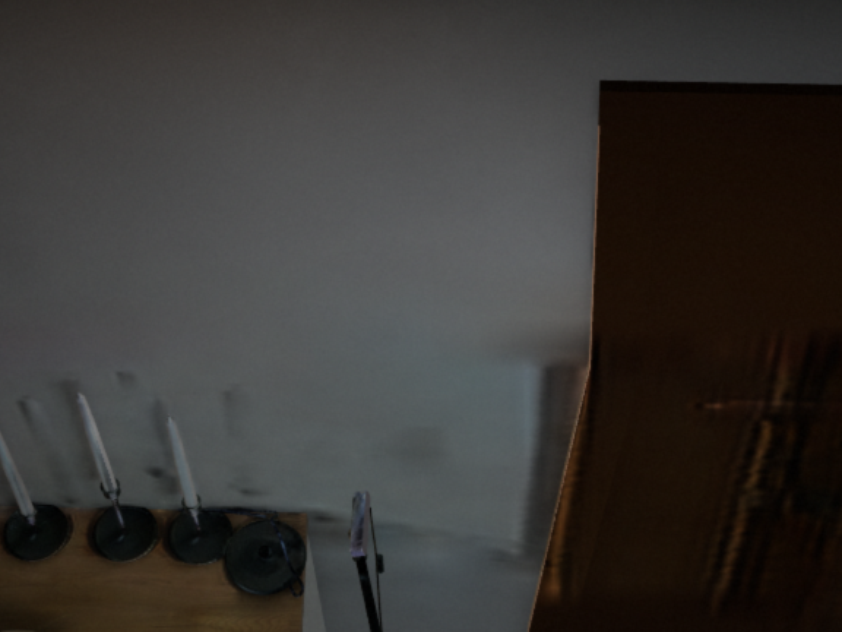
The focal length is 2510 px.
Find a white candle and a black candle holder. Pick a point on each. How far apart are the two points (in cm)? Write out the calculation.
White candle: pixel (183, 479), depth ≈ 428.1 cm
Black candle holder: pixel (200, 530), depth ≈ 448.7 cm
Gap in the image plane ≈ 10.5 cm
Depth gap = 448.7 − 428.1 = 20.6 cm
Distance = √(gap in the image plane² + depth gap²) = √(10.5² + 20.6²) = 23.1 cm
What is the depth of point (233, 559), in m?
4.471
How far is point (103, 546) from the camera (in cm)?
450.2
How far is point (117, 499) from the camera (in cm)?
439.8
